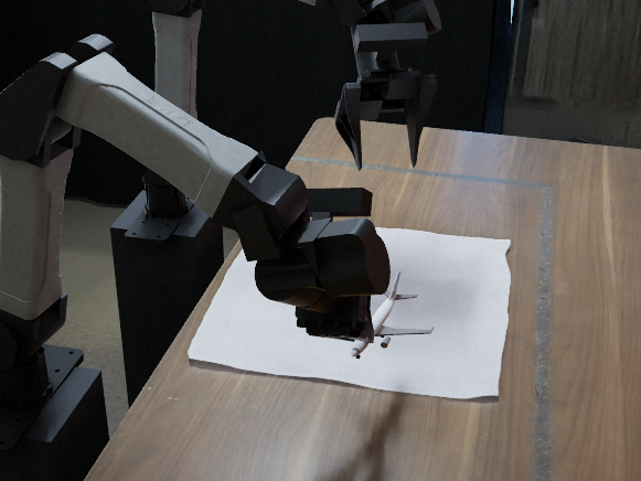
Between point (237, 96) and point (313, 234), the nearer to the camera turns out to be point (313, 234).
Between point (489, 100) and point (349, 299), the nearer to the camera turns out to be point (349, 299).
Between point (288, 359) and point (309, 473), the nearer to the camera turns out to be point (309, 473).
